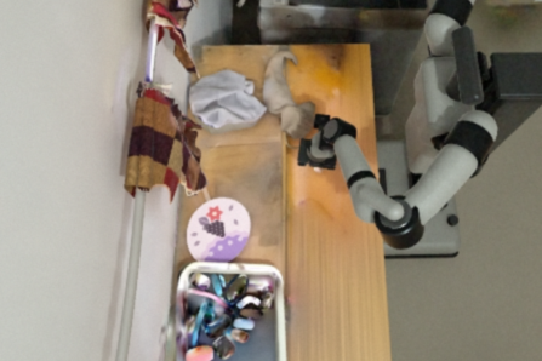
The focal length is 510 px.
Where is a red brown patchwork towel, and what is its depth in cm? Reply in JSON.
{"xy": [173, 3], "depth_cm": 105.2}
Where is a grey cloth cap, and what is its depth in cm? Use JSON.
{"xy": [212, 99], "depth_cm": 144.2}
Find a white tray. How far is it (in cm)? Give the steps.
Pixel: (268, 349)
Endpoints: (176, 331), (284, 331)
Size in the image = 284 − 176 = 108 px
Physical size ≈ 26.2 cm
Depth = focal length × physical size / size in the image = 510 × 26.2 / 108 = 123.7 cm
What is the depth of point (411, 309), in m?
2.077
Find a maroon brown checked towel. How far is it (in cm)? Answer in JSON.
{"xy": [159, 143], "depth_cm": 91.7}
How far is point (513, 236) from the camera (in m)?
2.212
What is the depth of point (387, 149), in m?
2.134
